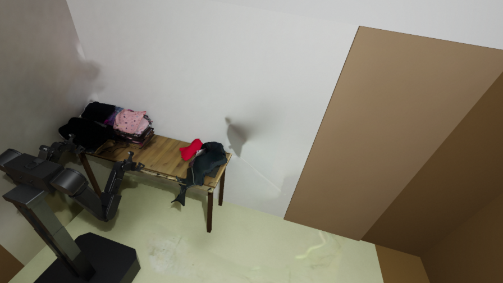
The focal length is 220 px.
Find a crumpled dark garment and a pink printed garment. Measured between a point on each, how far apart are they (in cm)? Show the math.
Crumpled dark garment: at (204, 163), depth ~ 194.4 cm
Pink printed garment: at (126, 118), depth ~ 212.1 cm
Difference across the image ~ 88.8 cm
Depth difference = 212.1 - 194.4 = 17.7 cm
Total distance = sqrt(difference across the image**2 + depth difference**2) = sqrt(88.8**2 + 17.7**2) = 90.5 cm
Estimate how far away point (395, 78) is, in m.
1.514
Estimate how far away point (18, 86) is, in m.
1.625
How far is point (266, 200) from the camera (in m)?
2.599
